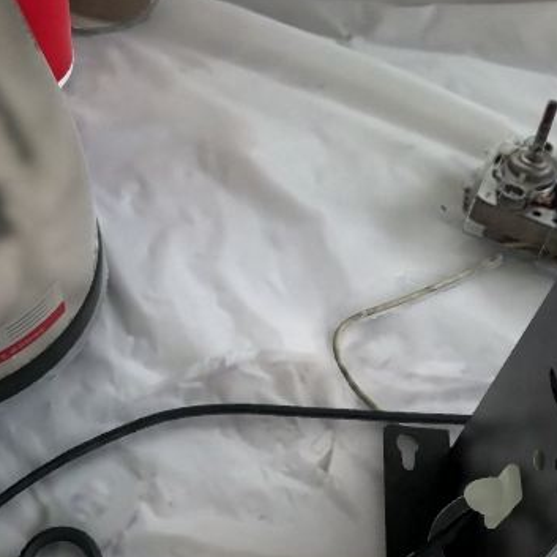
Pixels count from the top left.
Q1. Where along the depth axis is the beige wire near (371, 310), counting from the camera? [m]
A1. ~0.454m

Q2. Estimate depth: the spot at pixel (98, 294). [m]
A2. ~0.443m

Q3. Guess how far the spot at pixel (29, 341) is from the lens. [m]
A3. ~0.388m

